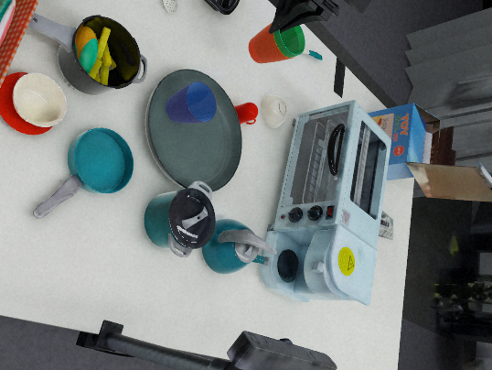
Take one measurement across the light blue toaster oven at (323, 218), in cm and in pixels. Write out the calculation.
Actual size ≈ 46.6 cm
Edge pixels: (312, 299), (340, 103)
Apparent size = sqrt((340 - 312)^2 + (299 - 103)^2) = 198 px
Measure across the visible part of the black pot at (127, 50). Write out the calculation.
Actual size ≈ 12.2 cm
Edge pixels: (60, 67), (120, 24)
Apparent size = sqrt((120 - 60)^2 + (67 - 24)^2) = 74 px
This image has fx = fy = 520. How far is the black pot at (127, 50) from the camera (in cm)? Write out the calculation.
Distance from the camera = focal length * actual size / apparent size = 520 * 12.2 / 74 = 85.7 cm
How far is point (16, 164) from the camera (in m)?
0.798
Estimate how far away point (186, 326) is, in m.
1.030
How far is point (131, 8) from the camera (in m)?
0.983
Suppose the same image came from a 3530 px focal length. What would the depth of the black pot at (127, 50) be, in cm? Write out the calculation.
Distance from the camera = focal length * actual size / apparent size = 3530 * 12.2 / 74 = 582.0 cm
